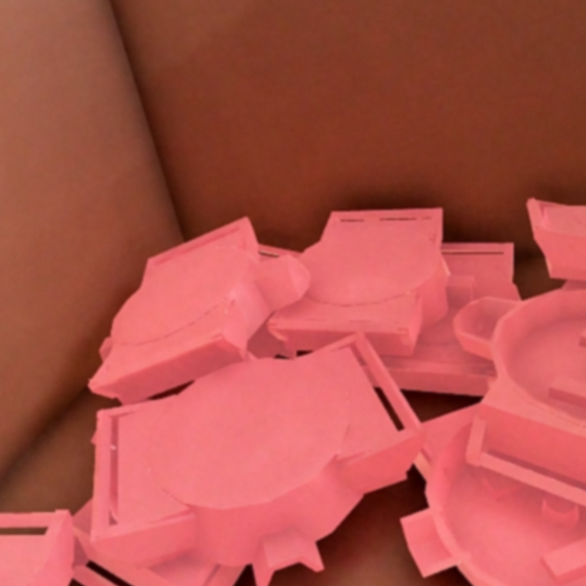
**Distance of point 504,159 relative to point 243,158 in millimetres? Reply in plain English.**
81 mm or so.

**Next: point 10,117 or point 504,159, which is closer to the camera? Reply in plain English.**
Point 10,117, it seems.

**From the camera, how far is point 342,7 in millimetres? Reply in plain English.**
169 mm from the camera.

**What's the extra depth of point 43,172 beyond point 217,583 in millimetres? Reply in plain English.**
Estimated 54 mm.

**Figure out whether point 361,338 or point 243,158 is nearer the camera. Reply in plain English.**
Point 361,338, it seems.

